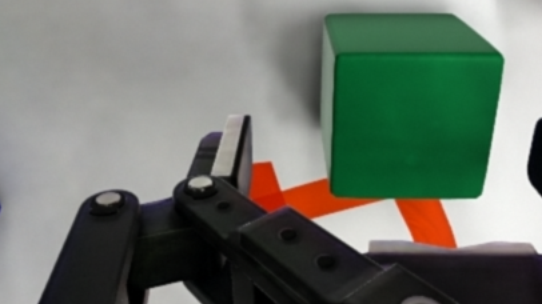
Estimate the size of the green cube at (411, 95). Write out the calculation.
Actual size ~ 6.5 cm
Edge pixels: (410, 198), (413, 13)
Size in the image = sqrt((413 - 410)**2 + (198 - 13)**2) = 185 px
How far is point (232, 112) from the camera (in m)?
0.21
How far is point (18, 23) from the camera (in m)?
0.20
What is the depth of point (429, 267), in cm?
9.0
